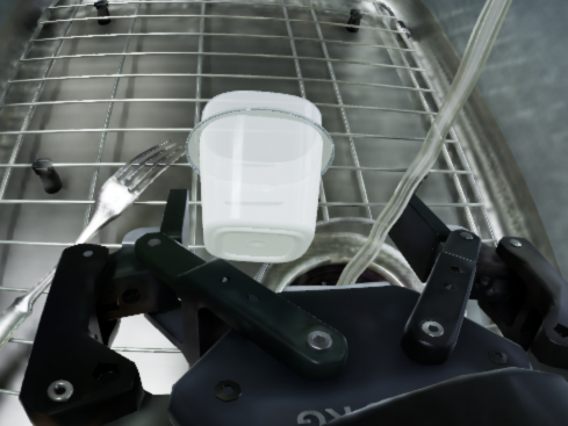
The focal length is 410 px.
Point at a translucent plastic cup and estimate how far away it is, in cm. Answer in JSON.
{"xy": [257, 199], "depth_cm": 16.6}
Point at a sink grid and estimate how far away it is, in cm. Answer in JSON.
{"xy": [43, 170], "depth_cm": 22.7}
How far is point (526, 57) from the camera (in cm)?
22.1
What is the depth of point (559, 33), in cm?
18.8
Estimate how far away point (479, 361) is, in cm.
7.5
